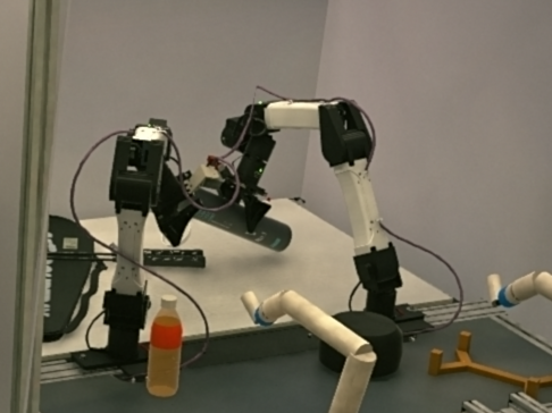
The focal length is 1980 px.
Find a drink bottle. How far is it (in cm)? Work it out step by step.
Location: (168, 384)
Edges: (161, 395), (169, 295)
Size in the image = √((169 − 161)² + (395 − 295)²) = 100 px
Real size ≈ 19.7 cm
Distance = focal length × real size ÷ size in the image = 1980 × 19.7 ÷ 100 = 390.1 cm
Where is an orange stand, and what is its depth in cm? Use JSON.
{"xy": [433, 368], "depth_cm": 395.3}
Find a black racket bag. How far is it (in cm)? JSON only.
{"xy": [64, 292], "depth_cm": 423.7}
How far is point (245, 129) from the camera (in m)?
4.266
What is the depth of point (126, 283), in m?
3.845
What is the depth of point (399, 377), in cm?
394.3
